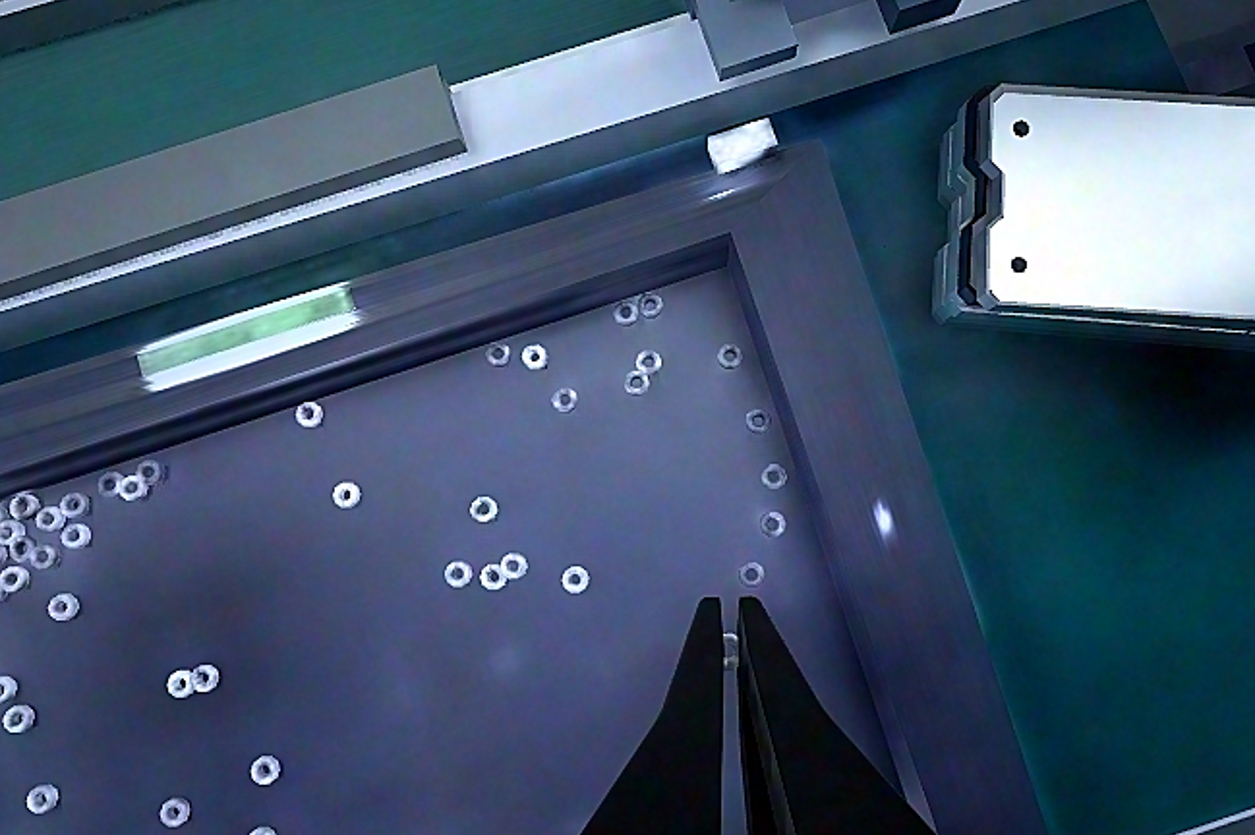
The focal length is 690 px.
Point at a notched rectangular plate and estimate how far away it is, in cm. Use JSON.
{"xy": [973, 130], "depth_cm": 15.9}
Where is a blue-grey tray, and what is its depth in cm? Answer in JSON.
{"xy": [343, 644], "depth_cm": 16.9}
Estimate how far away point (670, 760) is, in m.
0.076
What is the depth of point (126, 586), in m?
0.170
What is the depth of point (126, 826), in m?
0.165
